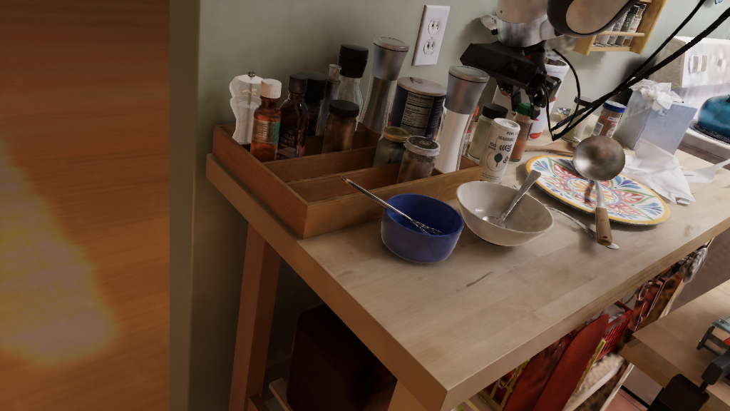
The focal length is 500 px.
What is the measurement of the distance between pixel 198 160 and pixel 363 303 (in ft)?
1.346

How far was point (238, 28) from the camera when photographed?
74.6 centimetres

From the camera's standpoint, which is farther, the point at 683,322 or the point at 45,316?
the point at 45,316

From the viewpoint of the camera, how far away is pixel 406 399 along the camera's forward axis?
0.646 m

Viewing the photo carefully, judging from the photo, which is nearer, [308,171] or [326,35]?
[308,171]

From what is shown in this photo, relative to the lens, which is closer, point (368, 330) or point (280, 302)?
point (368, 330)

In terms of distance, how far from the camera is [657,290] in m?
1.030

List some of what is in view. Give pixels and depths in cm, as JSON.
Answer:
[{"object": "white tissue", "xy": [657, 93], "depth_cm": 121.5}, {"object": "metal ladle", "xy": [589, 155], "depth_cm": 104.1}, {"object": "wooden utensil", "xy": [566, 149], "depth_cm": 115.2}]

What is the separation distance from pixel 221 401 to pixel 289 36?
0.835 meters

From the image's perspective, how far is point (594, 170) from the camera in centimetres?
103.2

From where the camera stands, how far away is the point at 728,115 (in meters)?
1.524

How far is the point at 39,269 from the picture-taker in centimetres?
181.5

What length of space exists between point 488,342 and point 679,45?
1387 mm

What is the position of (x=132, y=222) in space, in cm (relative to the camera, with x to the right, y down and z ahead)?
(-100.1, 7.5, 216.1)

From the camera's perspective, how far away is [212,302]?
0.992 metres

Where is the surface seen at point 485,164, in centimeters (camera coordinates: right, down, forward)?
(21.7, -7.4, 90.3)

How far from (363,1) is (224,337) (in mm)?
722

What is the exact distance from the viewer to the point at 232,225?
0.925m
